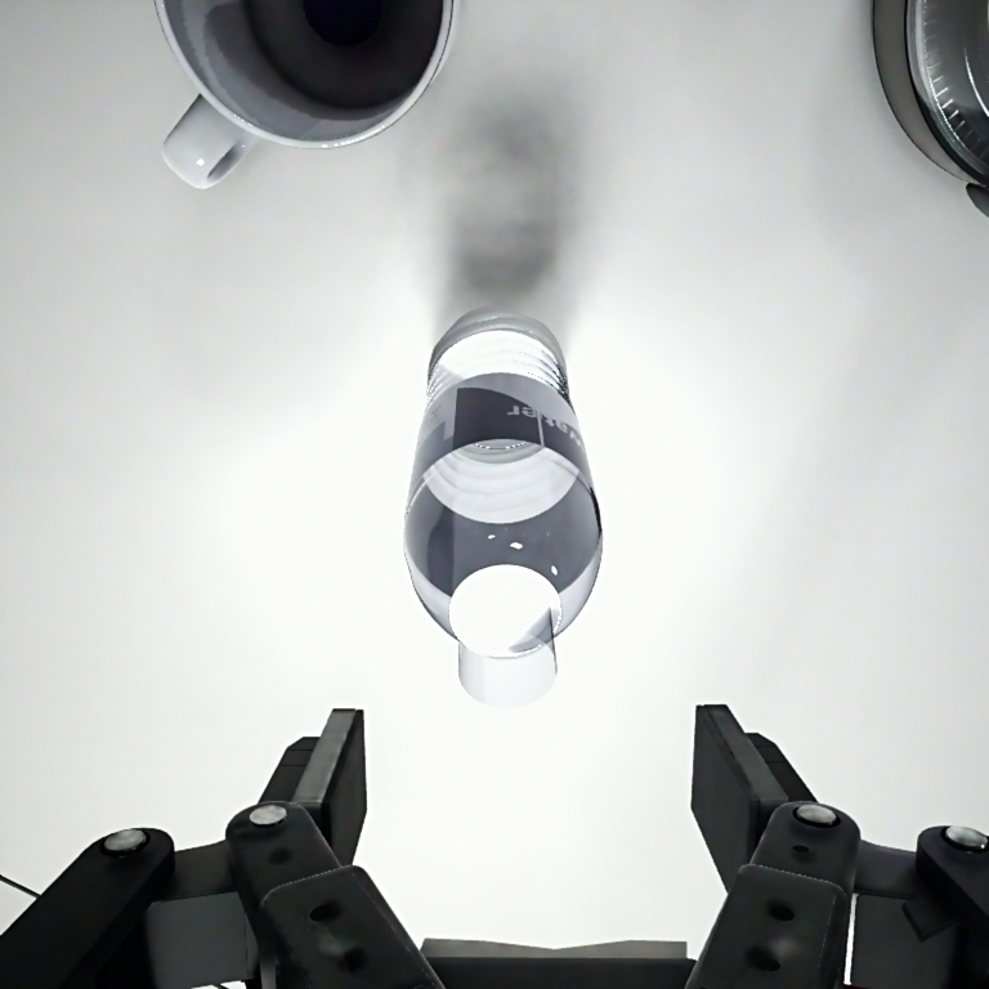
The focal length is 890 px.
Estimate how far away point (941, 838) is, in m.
0.124
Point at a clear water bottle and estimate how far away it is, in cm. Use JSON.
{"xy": [475, 515], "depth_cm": 24.4}
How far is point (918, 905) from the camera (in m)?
0.116
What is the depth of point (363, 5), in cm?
32.2
